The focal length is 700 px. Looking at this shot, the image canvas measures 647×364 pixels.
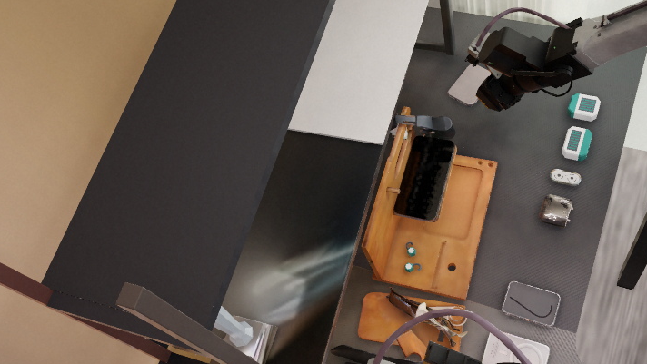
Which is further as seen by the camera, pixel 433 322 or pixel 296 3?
pixel 433 322

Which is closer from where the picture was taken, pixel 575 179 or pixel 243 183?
pixel 243 183

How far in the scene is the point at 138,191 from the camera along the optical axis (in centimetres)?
79.9

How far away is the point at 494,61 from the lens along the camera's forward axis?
112.4 cm

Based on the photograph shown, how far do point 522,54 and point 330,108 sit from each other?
1.052 feet

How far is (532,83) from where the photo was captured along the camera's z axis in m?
1.141

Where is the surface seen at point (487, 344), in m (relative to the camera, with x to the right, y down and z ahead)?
(0.276, 0.273, 1.174)

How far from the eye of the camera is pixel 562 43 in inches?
41.81

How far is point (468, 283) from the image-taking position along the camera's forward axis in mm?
1225

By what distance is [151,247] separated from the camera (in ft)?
2.503

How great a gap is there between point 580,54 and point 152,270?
0.694 metres

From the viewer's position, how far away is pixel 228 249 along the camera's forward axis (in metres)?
0.740

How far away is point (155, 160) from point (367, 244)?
42.7 cm

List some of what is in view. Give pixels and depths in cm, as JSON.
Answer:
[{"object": "grey rectangular case", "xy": [541, 311], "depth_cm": 118.2}, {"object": "wooden organizer", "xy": [380, 249], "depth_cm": 120.8}, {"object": "black phone", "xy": [424, 202], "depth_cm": 123.7}, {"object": "grey curved band", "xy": [440, 125], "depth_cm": 122.7}, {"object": "white teal block", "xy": [588, 107], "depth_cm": 131.0}]

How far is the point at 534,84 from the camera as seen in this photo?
1.140 m

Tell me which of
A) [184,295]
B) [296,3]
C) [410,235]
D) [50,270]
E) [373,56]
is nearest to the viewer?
[184,295]

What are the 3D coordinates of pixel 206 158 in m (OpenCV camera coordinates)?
(-0.133, -0.027, 0.797)

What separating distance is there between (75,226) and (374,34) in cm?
63.8
